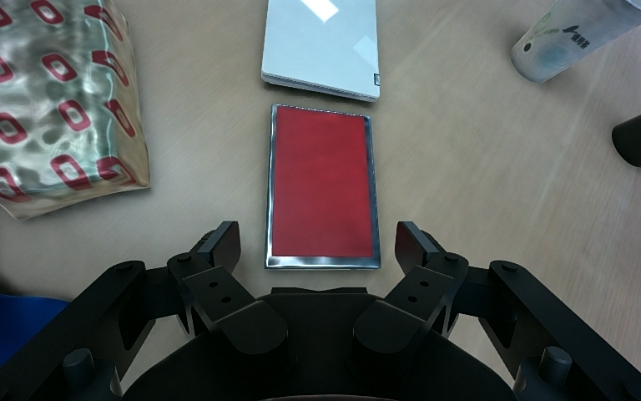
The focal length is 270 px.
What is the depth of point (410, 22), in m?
0.29
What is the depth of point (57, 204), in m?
0.16
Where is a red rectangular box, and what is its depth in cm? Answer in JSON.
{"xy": [325, 163], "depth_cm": 20.5}
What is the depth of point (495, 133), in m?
0.27
